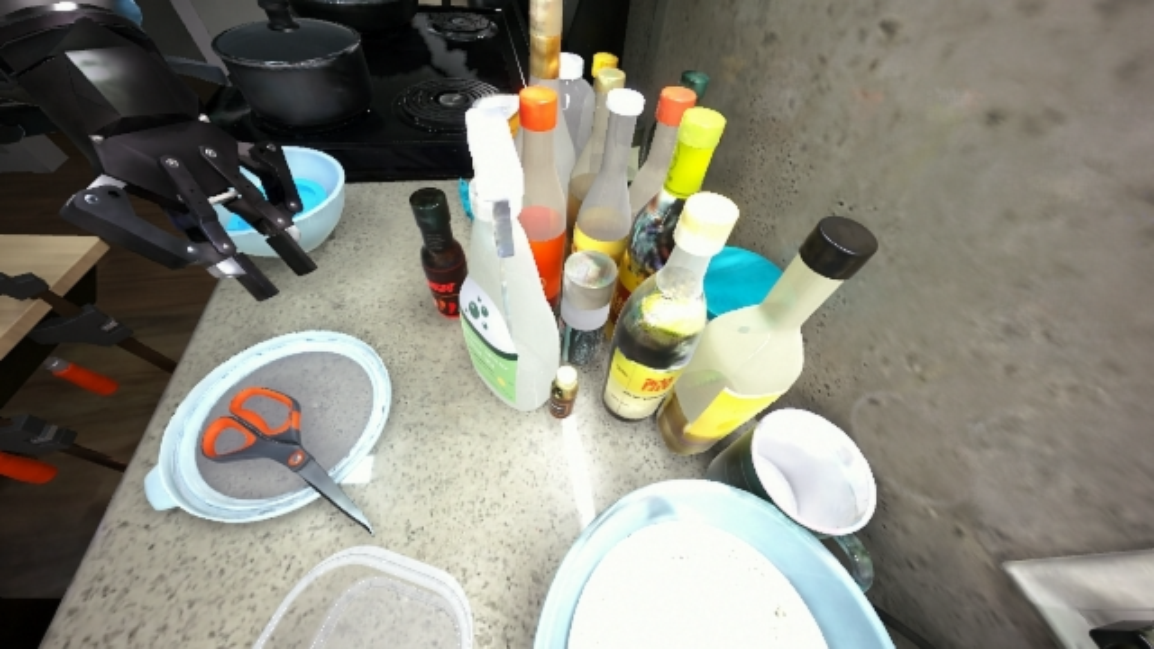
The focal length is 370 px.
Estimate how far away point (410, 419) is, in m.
0.375
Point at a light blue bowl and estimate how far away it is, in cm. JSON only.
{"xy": [792, 550], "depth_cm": 26.4}
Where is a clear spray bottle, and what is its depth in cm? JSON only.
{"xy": [494, 336], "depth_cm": 29.7}
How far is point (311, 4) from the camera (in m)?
0.773
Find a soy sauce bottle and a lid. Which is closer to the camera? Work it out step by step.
Soy sauce bottle: at (668, 321), depth ~ 25.8 cm
Lid: at (359, 404), depth ~ 37.5 cm
Compare the depths: 25.8 < 37.5
Answer: soy sauce bottle
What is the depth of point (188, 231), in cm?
26.5
